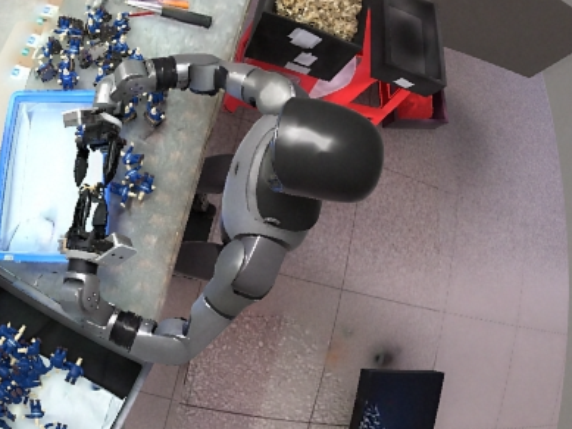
Query: What's the depth of the spot at <131, 249> in this frame? A rough figure will do.
Result: 60 centimeters
Query: Estimate the camera's range to the blue tray at <25, 96>. A rough figure will do.
Result: 75 centimeters
Query: depth check: the spot at <230, 87> vs the black box at <419, 49>, which is farther
Result: the black box at <419, 49>
